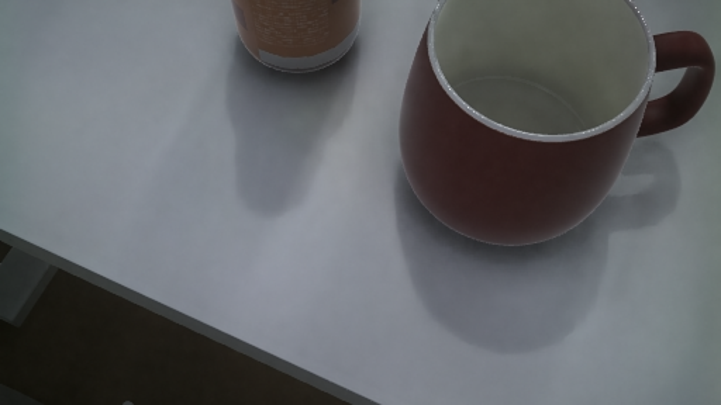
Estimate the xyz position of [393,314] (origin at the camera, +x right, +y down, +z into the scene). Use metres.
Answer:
(0.013, 0.045, 0.324)

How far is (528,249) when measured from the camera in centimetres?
33.7

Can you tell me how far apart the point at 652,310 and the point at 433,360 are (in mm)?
93

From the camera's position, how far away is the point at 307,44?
349 mm

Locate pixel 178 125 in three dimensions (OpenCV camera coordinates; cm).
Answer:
(-8.3, -3.5, 36.3)

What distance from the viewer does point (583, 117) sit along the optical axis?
1.152ft

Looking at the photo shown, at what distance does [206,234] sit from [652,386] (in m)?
0.191

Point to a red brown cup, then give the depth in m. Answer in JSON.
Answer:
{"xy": [534, 130], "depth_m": 0.350}

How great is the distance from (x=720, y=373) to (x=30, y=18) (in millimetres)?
349

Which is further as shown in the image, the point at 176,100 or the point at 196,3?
the point at 196,3

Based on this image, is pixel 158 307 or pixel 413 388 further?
pixel 158 307

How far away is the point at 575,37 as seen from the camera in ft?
1.070

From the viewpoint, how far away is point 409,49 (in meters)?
0.381

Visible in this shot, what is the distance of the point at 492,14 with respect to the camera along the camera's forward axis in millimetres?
325

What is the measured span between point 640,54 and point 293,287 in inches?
6.36

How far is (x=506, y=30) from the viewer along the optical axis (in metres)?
0.337

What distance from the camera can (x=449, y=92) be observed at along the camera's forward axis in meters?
0.266

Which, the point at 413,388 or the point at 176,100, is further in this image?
the point at 176,100
